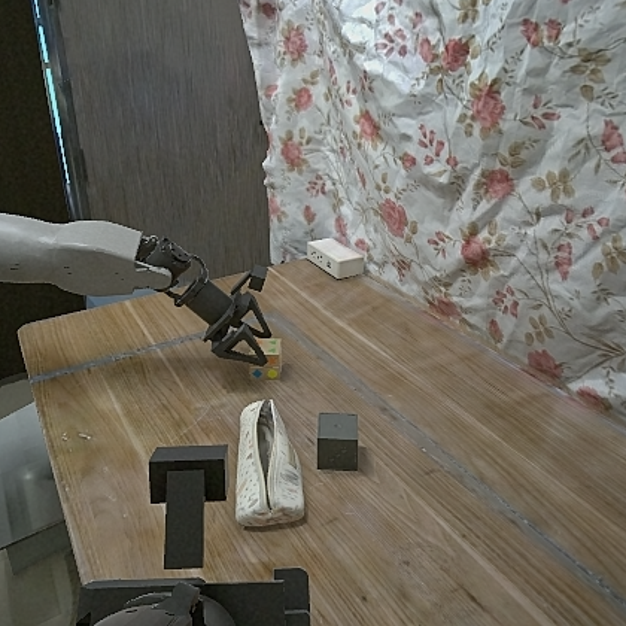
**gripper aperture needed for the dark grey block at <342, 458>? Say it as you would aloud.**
Fifty-one millimetres

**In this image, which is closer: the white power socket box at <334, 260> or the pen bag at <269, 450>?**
The pen bag

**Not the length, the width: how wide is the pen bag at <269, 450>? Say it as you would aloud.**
Eighty-three millimetres

